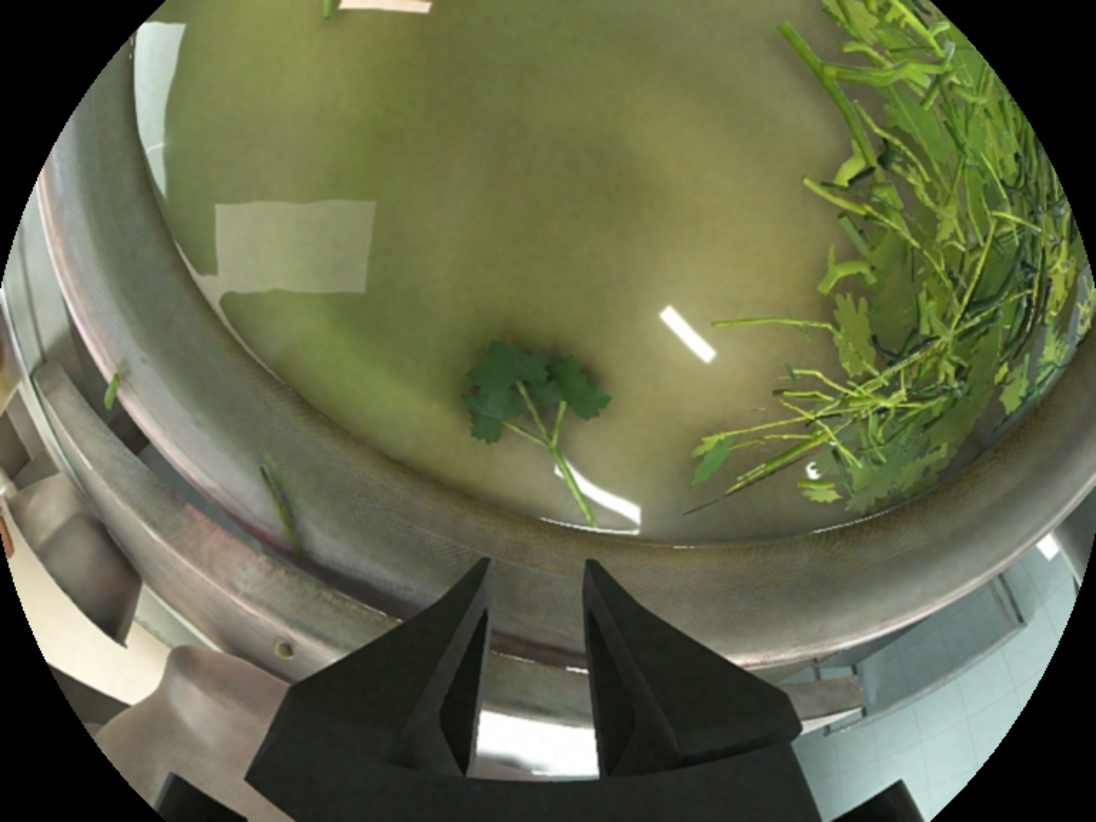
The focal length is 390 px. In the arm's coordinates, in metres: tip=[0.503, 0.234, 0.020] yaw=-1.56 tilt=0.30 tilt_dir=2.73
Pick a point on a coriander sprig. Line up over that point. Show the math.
Coriander sprig: pixel (518, 367)
Spot straight below the gripper: (555, 466)
Error right in the image ≈ -0.011 m
Error up in the image ≈ 0.047 m
Image right, in the arm's axes = (cos(yaw), sin(yaw)) = (cos(-1.56), sin(-1.56)) = (0.011, -1.000)
Image up, in the arm's axes = (-sin(yaw), cos(yaw)) = (1.000, 0.011)
Move = error right × image right + error up × image up = -0.011 × (0.011, -1.000) + 0.047 × (1.000, 0.011) = (0.047, 0.012) m
Target = tip + move = (0.503, 0.234) + (0.047, 0.012) = (0.550, 0.246) m
Distance to move = √(0.047² + 0.012²) = 0.049 m
Lined up to begin with (within 0.02 m)? 0.049 ≥ 0.02, so no
